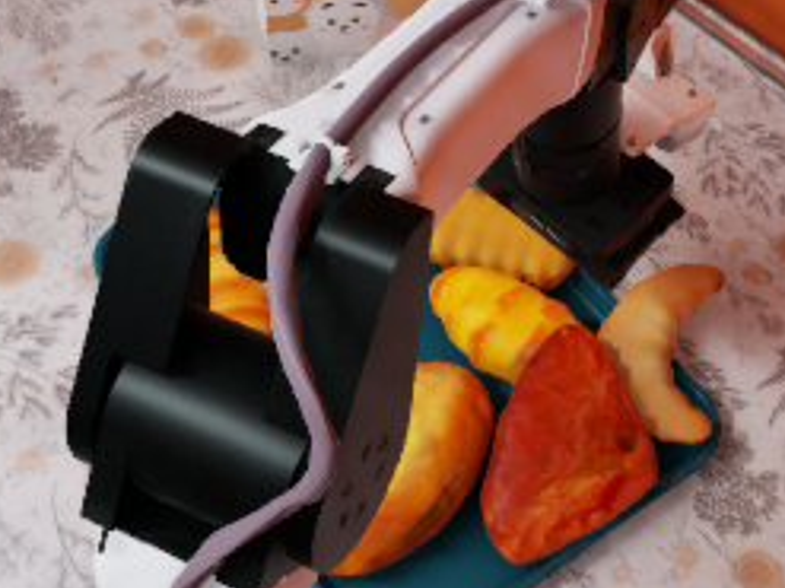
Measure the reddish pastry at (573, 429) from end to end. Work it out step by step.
Physical span ≈ 10.1 cm
Edge pixels: (486, 477), (631, 398)
Apparent span = √((631 − 486)² + (477 − 398)²) = 165 px
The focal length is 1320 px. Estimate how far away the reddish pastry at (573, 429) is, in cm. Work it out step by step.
Distance from the camera = focal length × physical span / apparent span = 1320 × 10.1 / 165 = 80.8 cm
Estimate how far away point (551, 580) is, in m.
0.773
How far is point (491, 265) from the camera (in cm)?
87.4
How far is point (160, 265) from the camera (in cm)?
39.8
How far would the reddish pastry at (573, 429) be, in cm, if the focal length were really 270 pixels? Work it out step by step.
Distance from the camera = focal length × physical span / apparent span = 270 × 10.1 / 165 = 16.5 cm
